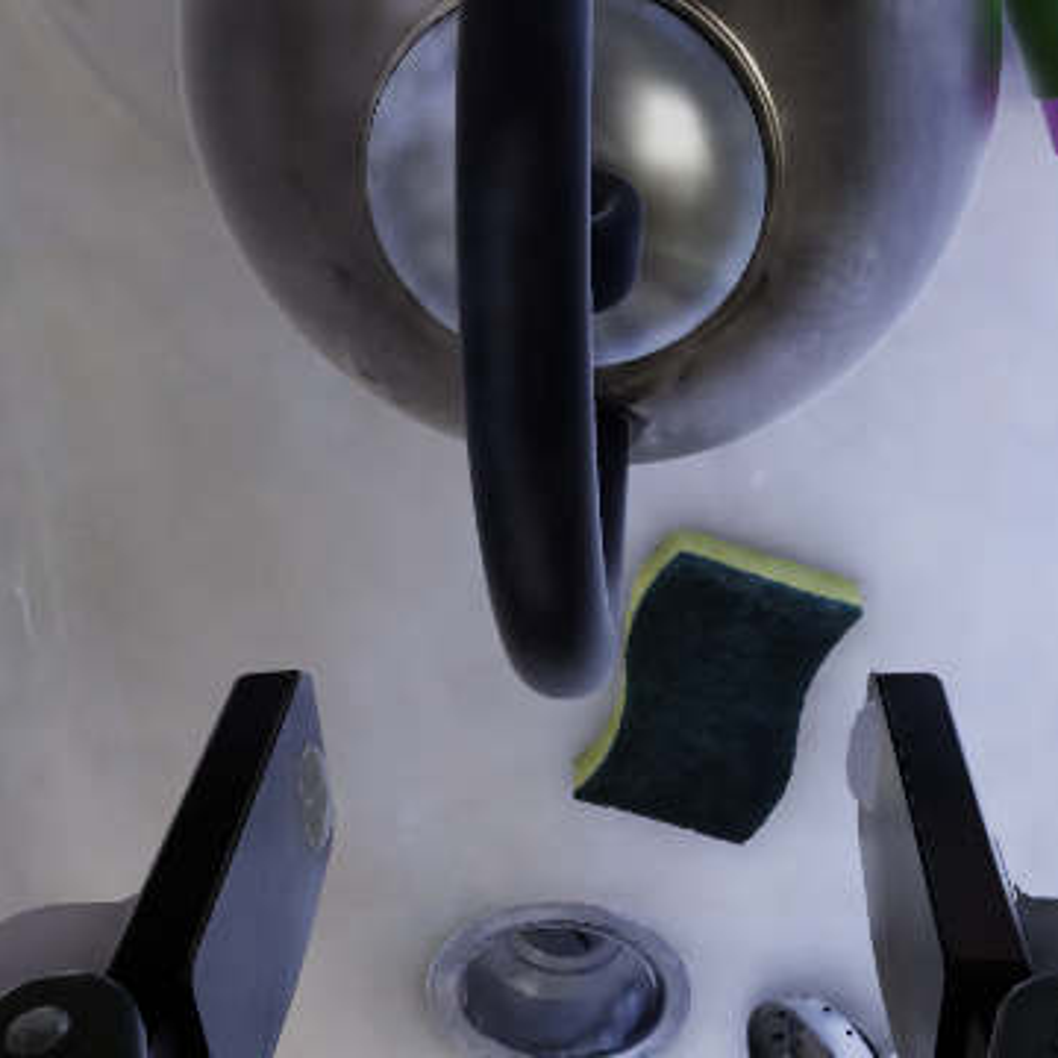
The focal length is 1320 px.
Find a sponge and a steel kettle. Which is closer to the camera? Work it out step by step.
Sponge: pixel (706, 747), depth ≈ 47.3 cm
Steel kettle: pixel (521, 407), depth ≈ 16.1 cm
Compare the depths: 16.1 < 47.3
Answer: steel kettle
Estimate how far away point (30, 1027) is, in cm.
8.5
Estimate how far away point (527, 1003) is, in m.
0.622
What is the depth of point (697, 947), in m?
0.565
